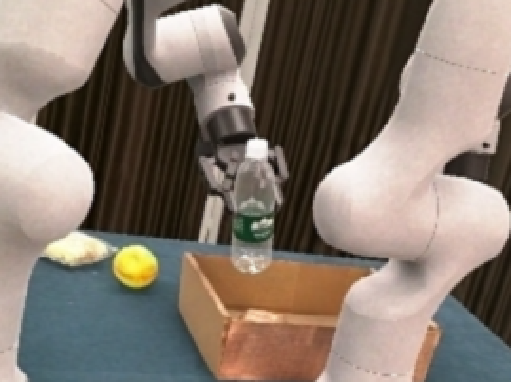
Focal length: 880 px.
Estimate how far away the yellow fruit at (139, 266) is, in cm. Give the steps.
True size: about 7.4 cm
Endpoints: (114, 266), (157, 266)
Apparent size = 157 - 114 = 43 px
Distance from the camera = focal length * true size / apparent size = 880 * 7.4 / 43 = 151.4 cm
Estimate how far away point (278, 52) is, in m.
2.12
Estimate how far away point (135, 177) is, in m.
2.13
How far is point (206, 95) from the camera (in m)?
1.39
